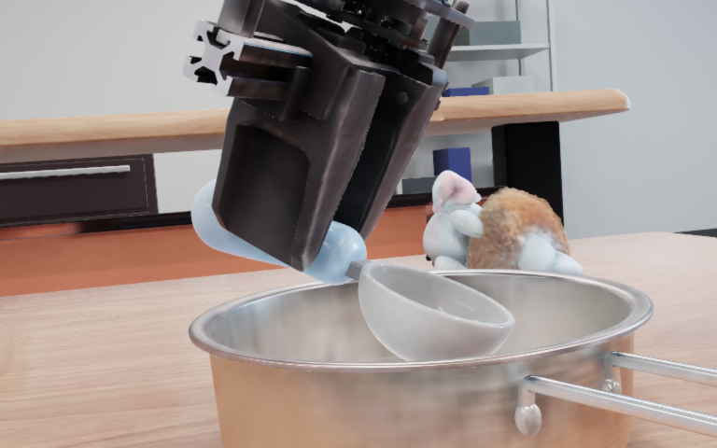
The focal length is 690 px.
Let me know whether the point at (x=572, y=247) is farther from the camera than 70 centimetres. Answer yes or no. no
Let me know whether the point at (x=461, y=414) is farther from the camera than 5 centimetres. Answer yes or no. yes
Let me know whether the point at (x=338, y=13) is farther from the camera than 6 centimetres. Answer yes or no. yes
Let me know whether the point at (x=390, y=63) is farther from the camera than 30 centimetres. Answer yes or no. no
